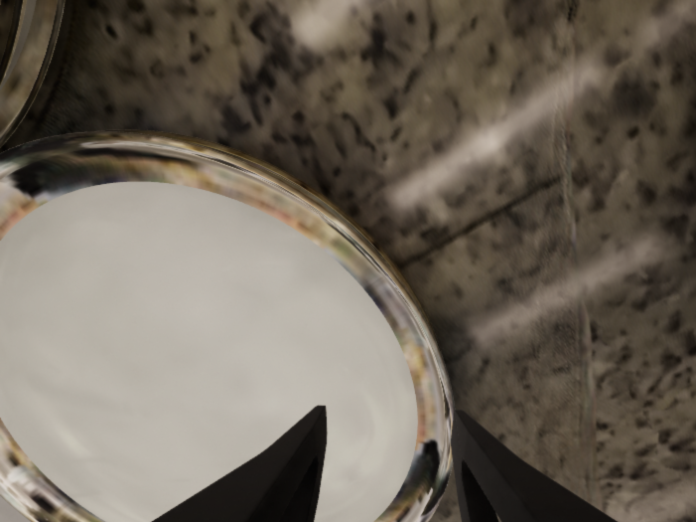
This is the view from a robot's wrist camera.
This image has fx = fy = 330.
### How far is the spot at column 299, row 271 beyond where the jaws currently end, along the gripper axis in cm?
8.8 centimeters

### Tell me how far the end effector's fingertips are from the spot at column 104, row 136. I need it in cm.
18.0 centimeters

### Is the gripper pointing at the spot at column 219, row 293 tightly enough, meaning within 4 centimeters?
No

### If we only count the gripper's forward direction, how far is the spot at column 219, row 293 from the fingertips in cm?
9.1 centimeters

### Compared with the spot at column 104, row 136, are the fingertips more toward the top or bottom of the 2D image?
Bottom

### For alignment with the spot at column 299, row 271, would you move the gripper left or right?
Left

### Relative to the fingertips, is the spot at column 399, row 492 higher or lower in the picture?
Lower

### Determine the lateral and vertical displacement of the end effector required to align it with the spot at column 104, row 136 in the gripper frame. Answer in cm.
13.3 centimeters left; 9.3 centimeters up

